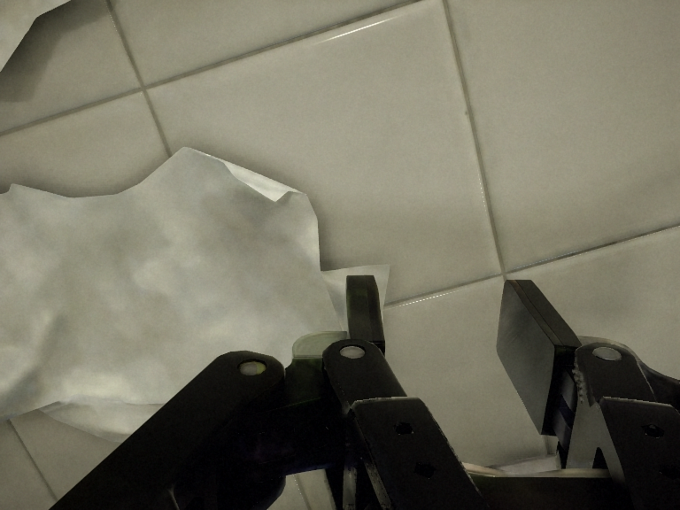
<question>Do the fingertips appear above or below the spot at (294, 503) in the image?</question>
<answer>In the image, the fingertips are above the spot at (294, 503).</answer>
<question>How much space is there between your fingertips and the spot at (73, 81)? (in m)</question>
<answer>0.156 m, roughly.</answer>
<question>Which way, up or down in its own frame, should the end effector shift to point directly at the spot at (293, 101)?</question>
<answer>In the gripper frame, the vertical direction toward the spot at (293, 101) is up.</answer>
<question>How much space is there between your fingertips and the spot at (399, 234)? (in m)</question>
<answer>0.091 m, roughly.</answer>
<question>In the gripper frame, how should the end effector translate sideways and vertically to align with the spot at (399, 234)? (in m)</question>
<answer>The gripper should go 0.002 m right and 0.010 m down.</answer>
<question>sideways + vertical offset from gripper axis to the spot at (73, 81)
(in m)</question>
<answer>The sideways and vertical offset from the gripper's axis to the spot at (73, 81) is 0.117 m left and 0.049 m up.</answer>
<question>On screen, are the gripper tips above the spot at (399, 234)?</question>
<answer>No.</answer>
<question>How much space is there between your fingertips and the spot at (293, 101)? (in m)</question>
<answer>0.107 m, roughly.</answer>
